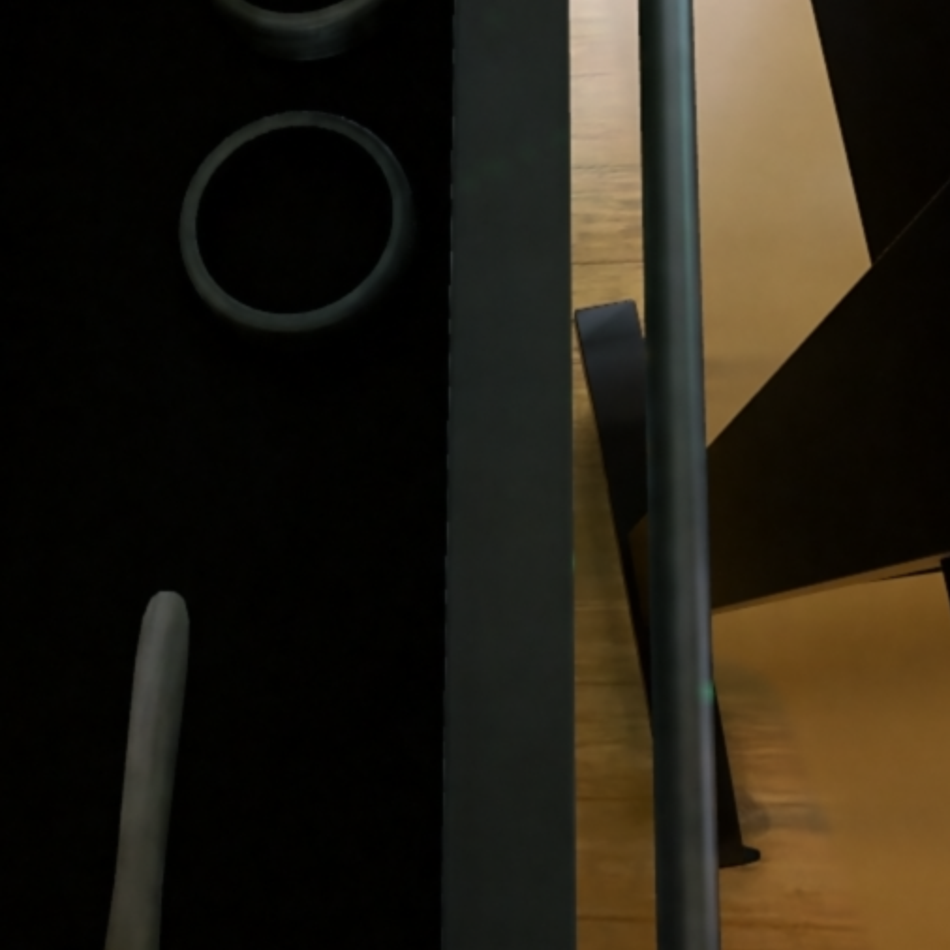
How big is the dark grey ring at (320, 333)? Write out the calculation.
Physical span ≈ 8.6 cm
Opposite edges: (193, 284), (406, 178)
Span in the image = √((406 − 193)² + (284 − 178)²) = 238 px
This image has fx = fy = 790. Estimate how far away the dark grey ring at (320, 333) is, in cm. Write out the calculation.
Depth = focal length × physical span ÷ span in the image = 790 × 8.6 ÷ 238 = 28.5 cm
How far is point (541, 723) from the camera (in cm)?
13.7
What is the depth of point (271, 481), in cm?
29.3
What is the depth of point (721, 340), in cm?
100.3
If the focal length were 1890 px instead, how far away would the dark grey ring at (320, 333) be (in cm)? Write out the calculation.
Depth = focal length × physical span ÷ span in the image = 1890 × 8.6 ÷ 238 = 68.3 cm
